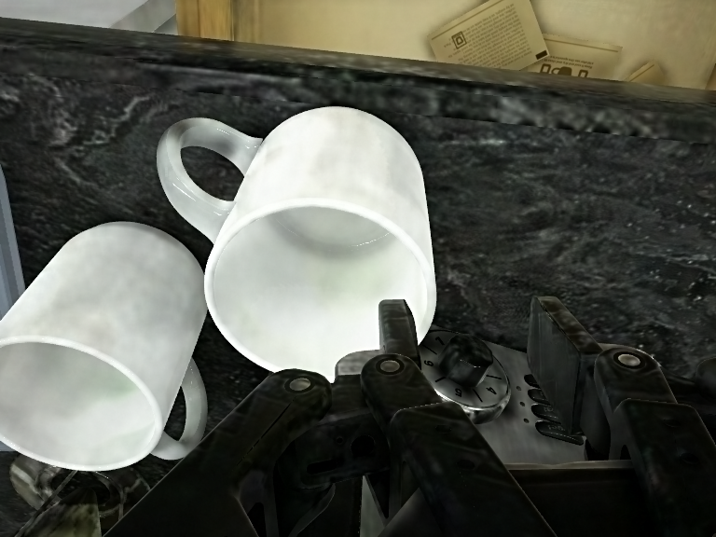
Operator: Depth to the spot at 158,397, please. [millimeters] Digits only.
Robot: 237
Operator: How far into the scene is the spot at 161,98, counting from the camera? [millimeters] Digits only.
Robot: 258
Operator: Depth-wise, the spot at 709,72 or the spot at 150,89: which comes first?
Robot: spot at 150,89
